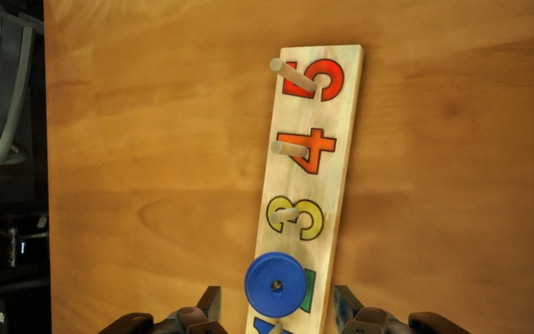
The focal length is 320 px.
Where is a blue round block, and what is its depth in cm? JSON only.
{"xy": [274, 265], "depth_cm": 19.1}
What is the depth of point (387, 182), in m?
0.192
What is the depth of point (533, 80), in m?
0.159
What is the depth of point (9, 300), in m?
1.053
